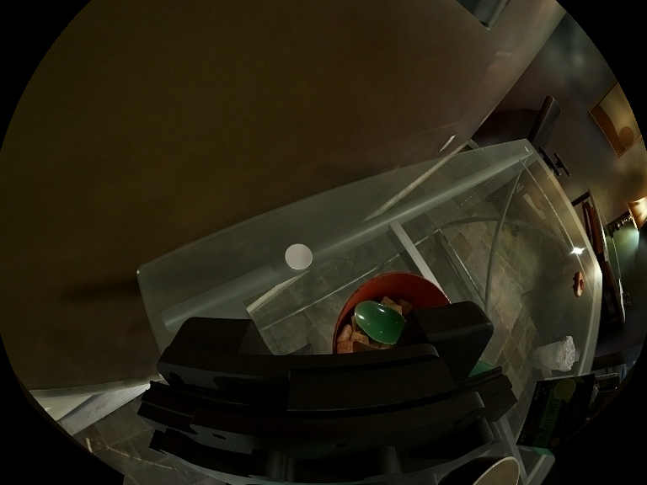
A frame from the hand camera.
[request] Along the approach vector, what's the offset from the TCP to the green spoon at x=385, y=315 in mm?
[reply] 42
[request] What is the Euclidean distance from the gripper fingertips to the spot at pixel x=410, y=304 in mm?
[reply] 92
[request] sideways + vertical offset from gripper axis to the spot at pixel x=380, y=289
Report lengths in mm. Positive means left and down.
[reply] [-44, -10]
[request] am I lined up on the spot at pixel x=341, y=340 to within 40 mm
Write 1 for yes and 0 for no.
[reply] 1
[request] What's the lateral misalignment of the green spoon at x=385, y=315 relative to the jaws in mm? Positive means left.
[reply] -49
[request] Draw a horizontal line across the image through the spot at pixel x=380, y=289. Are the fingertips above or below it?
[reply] below
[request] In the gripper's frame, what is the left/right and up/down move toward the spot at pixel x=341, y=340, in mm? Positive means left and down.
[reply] [-9, 19]
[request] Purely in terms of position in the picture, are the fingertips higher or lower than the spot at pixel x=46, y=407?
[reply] higher
